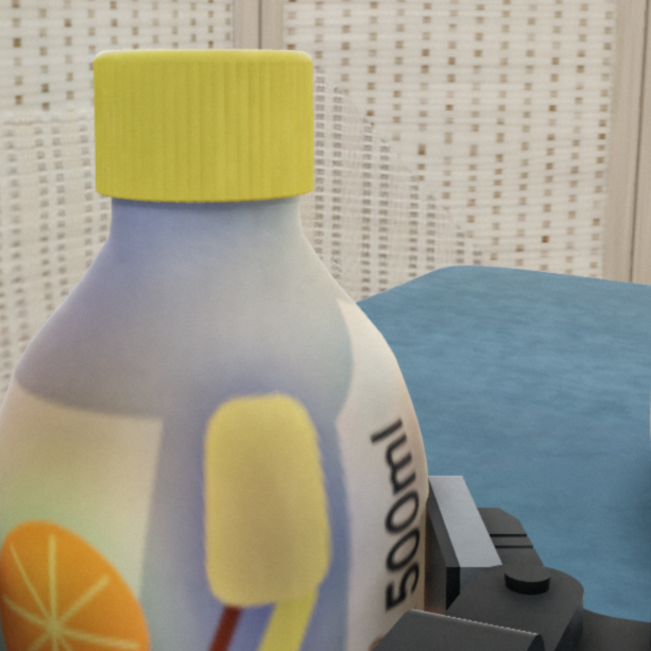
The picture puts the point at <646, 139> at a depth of 1.440 meters.
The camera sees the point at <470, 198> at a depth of 1.442 meters.
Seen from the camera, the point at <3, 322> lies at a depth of 1.063 meters.
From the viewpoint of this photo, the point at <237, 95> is 0.133 meters away.
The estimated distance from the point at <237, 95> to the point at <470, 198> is 1.332 meters.
